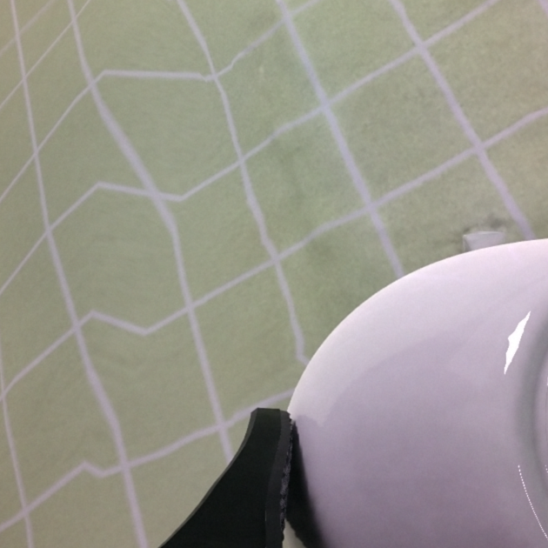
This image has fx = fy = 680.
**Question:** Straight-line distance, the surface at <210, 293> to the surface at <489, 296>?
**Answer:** around 18.3 cm

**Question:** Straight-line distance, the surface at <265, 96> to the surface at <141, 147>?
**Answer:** around 6.3 cm

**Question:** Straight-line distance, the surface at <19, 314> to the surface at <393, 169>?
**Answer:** around 17.9 cm

